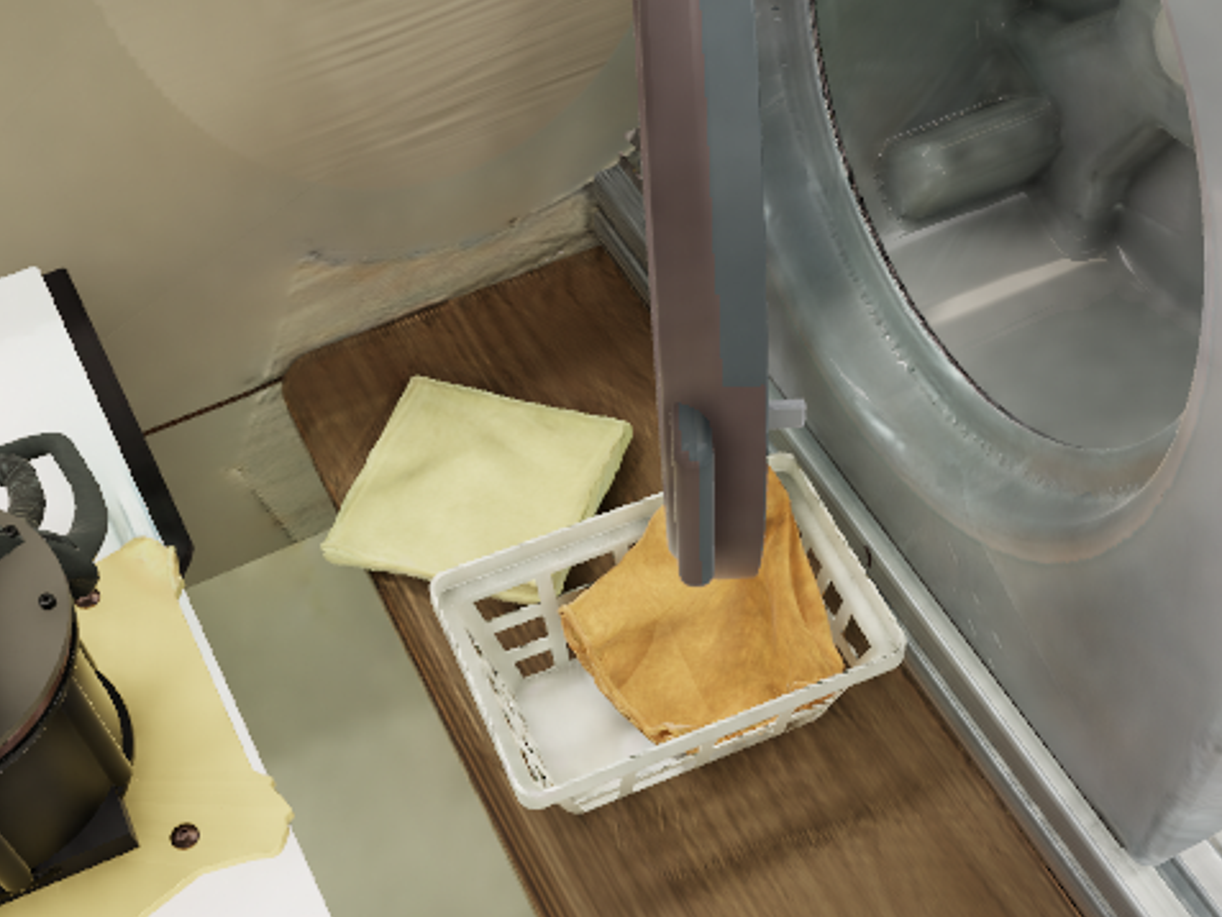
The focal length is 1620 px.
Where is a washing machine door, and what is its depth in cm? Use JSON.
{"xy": [703, 290], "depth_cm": 37.9}
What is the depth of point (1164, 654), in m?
0.479
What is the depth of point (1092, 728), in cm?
54.2
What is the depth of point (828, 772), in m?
0.620
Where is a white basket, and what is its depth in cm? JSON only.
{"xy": [618, 764], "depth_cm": 55.0}
